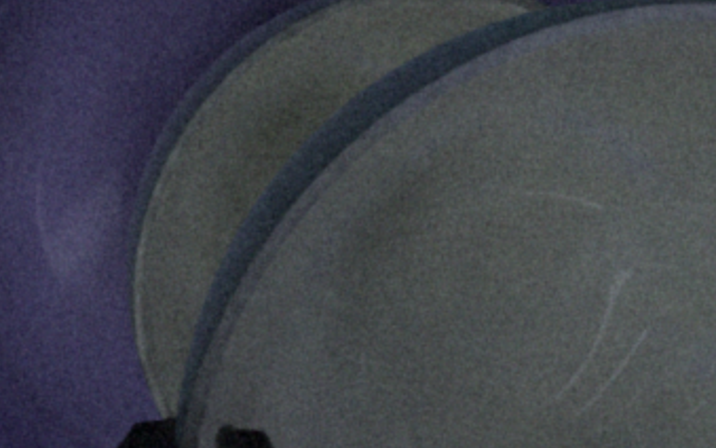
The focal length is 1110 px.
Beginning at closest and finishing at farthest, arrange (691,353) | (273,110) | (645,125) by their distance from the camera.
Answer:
(645,125) → (691,353) → (273,110)

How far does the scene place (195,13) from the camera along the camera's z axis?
0.862 feet

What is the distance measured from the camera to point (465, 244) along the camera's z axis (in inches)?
7.58

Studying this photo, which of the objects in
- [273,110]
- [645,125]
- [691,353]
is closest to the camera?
[645,125]

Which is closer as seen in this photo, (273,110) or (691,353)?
(691,353)

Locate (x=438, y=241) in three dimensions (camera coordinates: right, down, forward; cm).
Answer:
(1.4, 0.3, 19.1)

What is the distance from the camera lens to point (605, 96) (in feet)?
0.566

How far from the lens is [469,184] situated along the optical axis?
0.188 meters

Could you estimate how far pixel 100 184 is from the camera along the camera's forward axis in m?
0.266

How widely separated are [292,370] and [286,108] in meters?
0.101

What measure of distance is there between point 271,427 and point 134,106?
0.373ft

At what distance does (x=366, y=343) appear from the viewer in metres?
0.193

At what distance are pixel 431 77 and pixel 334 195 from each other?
0.051 meters

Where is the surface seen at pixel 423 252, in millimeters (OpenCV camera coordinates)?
(11, 5, 191)

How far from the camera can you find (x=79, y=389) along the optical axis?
0.906 feet

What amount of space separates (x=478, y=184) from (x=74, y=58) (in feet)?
0.373

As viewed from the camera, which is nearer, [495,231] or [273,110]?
[495,231]

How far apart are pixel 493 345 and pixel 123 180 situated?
0.111 meters

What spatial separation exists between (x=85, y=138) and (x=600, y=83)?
5.41 inches

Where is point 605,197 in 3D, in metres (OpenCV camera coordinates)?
(0.042, -0.005, 0.193)

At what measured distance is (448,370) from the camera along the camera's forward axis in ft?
0.652

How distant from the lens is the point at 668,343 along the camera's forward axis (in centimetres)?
20.0
